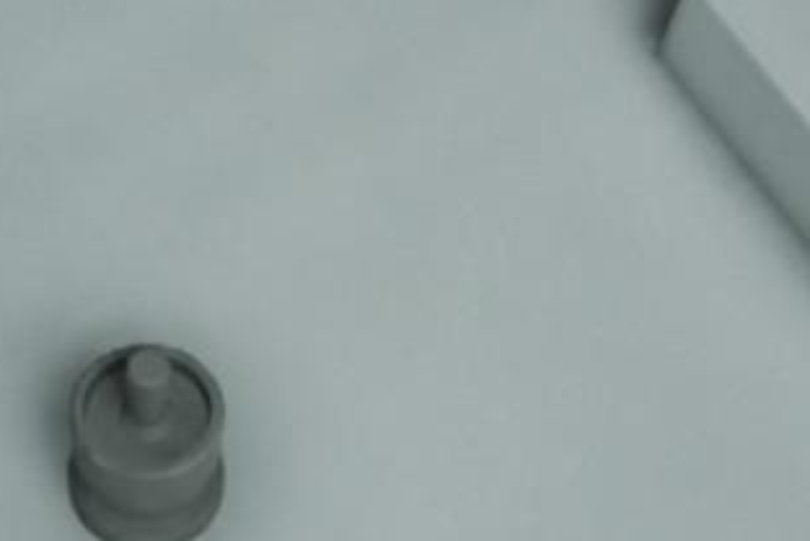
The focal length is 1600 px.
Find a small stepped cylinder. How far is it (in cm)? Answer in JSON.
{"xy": [151, 438], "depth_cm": 13.9}
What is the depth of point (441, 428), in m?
0.158
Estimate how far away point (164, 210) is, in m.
0.167
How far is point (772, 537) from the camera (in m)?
0.156
